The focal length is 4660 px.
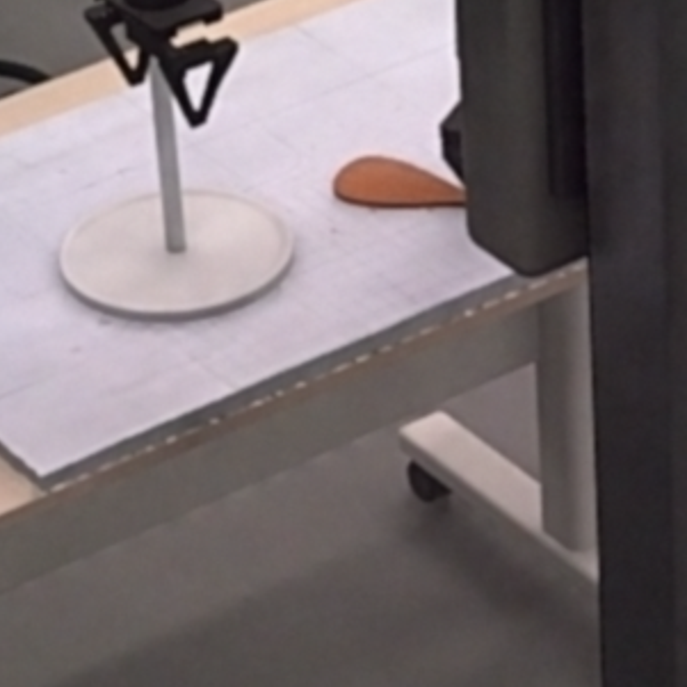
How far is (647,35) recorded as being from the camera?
3.409m

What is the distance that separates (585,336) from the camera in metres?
4.558

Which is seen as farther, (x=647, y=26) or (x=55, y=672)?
(x=55, y=672)

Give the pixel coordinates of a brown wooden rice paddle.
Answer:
(366,174)

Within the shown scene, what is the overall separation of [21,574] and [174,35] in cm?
78.5

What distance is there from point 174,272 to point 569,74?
678 mm

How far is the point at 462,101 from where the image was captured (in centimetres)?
360.3

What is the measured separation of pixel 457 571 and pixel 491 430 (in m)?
0.259

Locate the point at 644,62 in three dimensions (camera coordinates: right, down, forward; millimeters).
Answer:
(221, -206, 3425)

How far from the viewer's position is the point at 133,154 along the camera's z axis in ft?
14.120

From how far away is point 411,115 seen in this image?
4.333 metres

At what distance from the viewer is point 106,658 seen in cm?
473.5

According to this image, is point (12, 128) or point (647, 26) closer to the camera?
point (647, 26)

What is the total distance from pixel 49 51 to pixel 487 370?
4.491 ft

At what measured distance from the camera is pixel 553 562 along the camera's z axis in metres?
4.712

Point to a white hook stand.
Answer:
(195, 259)

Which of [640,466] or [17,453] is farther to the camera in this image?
[17,453]

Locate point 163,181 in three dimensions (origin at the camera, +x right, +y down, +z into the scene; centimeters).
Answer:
(-15.8, -14.2, 409.4)

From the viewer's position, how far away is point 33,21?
5.847 meters
